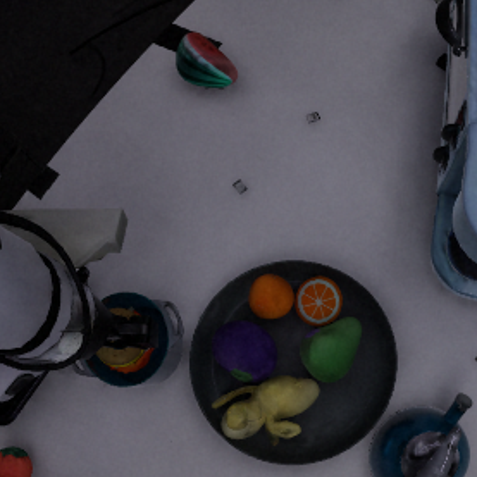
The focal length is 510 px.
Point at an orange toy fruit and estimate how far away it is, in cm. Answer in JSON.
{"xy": [262, 302], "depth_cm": 61.0}
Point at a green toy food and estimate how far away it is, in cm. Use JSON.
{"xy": [340, 336], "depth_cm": 57.7}
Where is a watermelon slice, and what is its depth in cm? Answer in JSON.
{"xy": [204, 54], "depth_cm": 73.8}
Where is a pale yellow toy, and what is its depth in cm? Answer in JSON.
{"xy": [272, 398], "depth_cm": 55.0}
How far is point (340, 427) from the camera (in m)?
0.587
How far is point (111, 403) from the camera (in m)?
0.624
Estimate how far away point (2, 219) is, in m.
0.339
